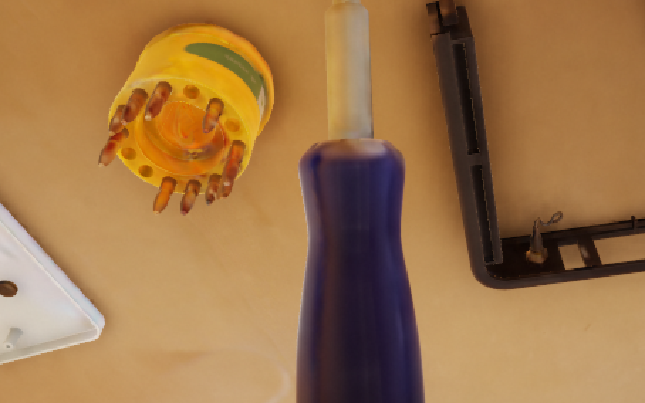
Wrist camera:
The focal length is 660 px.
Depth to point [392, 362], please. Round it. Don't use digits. nine centimetres
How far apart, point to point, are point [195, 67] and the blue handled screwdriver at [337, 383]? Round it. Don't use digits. twelve centimetres
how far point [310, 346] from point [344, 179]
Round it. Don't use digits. two centimetres
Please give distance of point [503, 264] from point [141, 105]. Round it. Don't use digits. fourteen centimetres
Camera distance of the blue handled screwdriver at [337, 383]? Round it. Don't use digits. nine centimetres
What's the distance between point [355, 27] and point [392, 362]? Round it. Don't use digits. five centimetres
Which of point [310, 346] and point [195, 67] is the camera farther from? point [195, 67]
